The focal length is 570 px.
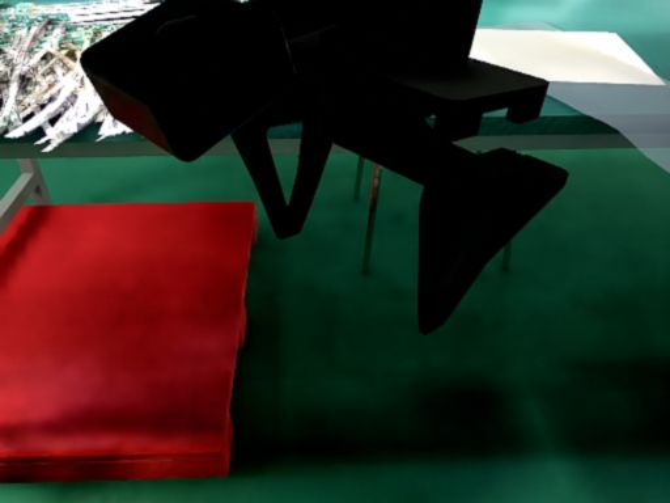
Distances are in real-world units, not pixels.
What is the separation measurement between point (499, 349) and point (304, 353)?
0.483 metres

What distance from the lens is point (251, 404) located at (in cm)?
127.5

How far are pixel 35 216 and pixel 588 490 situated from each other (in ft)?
5.269

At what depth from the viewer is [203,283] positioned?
1449 mm

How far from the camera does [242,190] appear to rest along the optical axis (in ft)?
6.546

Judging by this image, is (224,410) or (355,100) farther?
(224,410)

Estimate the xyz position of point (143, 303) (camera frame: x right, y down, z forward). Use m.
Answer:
(-0.470, 0.127, 1.390)

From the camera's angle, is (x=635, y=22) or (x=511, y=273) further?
(x=511, y=273)

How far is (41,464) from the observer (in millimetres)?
1082

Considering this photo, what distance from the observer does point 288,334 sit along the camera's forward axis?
4.739 ft

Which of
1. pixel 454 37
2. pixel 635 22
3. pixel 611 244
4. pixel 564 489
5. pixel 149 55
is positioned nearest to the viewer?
pixel 149 55

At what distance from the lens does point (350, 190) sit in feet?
6.548

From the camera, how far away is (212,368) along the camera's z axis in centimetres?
122.7

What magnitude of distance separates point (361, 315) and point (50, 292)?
2.594ft

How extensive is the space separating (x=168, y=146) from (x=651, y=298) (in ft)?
5.531

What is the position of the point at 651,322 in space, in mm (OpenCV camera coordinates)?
(824, 186, 1479)

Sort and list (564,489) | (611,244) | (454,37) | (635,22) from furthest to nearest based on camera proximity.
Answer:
(611,244) → (564,489) → (635,22) → (454,37)

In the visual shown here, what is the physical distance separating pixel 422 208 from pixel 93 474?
114.5 cm

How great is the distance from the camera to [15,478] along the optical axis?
1.107 m

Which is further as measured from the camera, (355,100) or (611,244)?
(611,244)

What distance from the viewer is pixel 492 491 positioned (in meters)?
1.110

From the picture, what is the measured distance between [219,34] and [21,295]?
1486 millimetres

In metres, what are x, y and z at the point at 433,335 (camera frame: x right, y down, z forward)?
(0.251, 0.214, 1.441)
